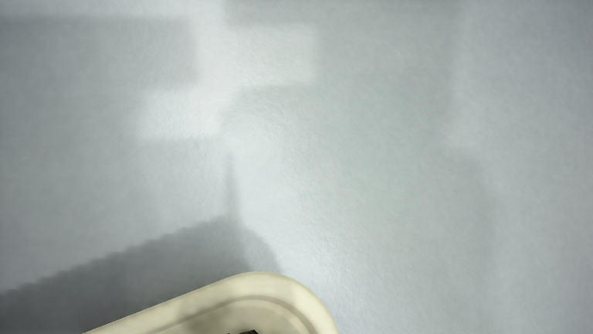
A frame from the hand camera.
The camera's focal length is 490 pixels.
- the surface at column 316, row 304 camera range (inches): 5.8
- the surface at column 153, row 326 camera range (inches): 5.3
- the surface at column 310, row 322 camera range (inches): 5.8
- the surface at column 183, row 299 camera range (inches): 5.4
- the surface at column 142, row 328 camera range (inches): 5.3
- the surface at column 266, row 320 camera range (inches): 6.2
